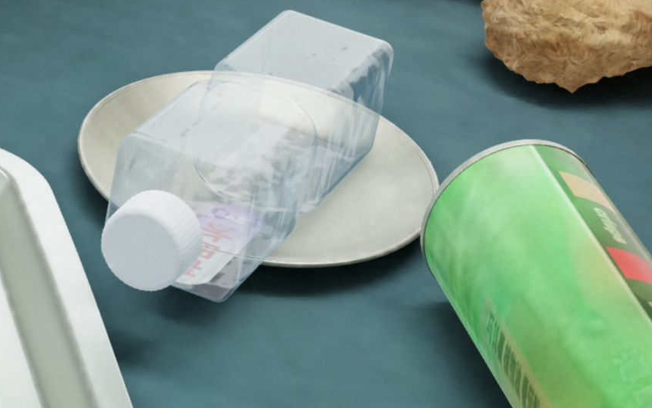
Prompt: Distance of the clear water bottle at pixel 274,102 from the lens?
(a) 55.8 cm
(b) 114.7 cm
(c) 80.0 cm
Response: c

Prompt: please estimate depth for the point at 122,9
(a) 96.4 cm
(b) 54.5 cm
(c) 170.4 cm
Response: a

Prompt: Need depth of the point at 126,236 from the camera.
(a) 73.7 cm
(b) 40.7 cm
(c) 133.5 cm
Response: a

Prompt: Estimate the camera's range to the point at 521,53.
(a) 38.5 cm
(b) 149.3 cm
(c) 60.4 cm
(d) 95.0 cm
Response: d

Prompt: Out of the point at 222,360 and the point at 451,102, which is closer in?
(a) the point at 222,360
(b) the point at 451,102
Response: a

